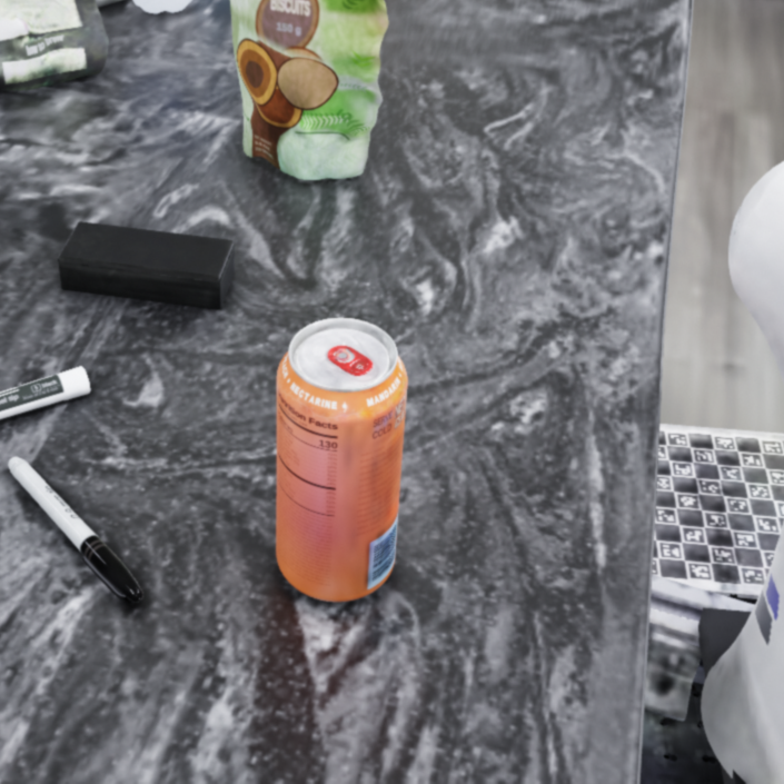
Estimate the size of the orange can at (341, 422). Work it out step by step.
Physical size ≈ 15.8 cm
Endpoints: (340, 601), (342, 318)
Size in the image = √((342 − 340)² + (601 − 318)²) = 283 px
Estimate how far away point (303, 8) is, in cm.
101.2
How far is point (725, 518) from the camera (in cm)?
109.0
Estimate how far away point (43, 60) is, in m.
1.195
